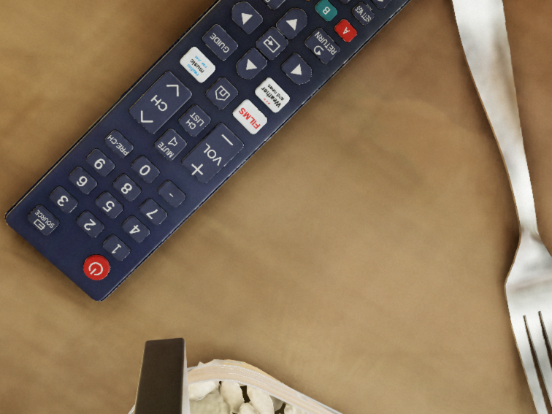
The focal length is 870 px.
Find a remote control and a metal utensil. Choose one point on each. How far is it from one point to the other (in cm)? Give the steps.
Remote control: pixel (334, 12), depth ~ 27.3 cm
Metal utensil: pixel (541, 285), depth ~ 32.4 cm
Offset across the image ~ 12.2 cm
Depth offset = 32.4 - 27.3 = 5.1 cm
Straight-line distance = sqrt(offset across the image**2 + depth offset**2) = sqrt(12.2**2 + 5.1**2) = 13.2 cm
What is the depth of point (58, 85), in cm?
29.9
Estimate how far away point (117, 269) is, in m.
0.295
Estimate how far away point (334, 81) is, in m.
0.303
